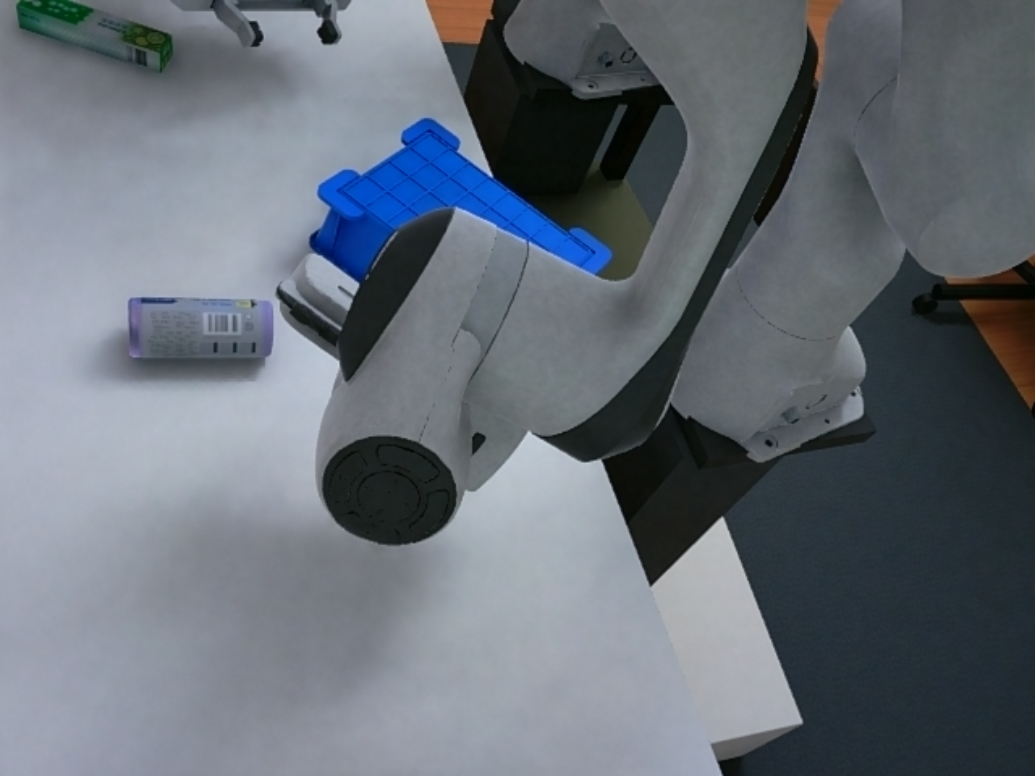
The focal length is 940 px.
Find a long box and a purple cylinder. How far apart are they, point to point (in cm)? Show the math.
Long box: pixel (84, 20), depth ≈ 93.7 cm
Purple cylinder: pixel (183, 325), depth ≈ 75.2 cm
Difference in the image plane ≈ 35.7 cm
Depth difference = 93.7 - 75.2 = 18.5 cm
Distance = √(difference in the image plane² + depth difference²) = √(35.7² + 18.5²) = 40.2 cm
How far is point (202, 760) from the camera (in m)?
0.62
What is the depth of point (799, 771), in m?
1.56
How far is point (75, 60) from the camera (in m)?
0.94
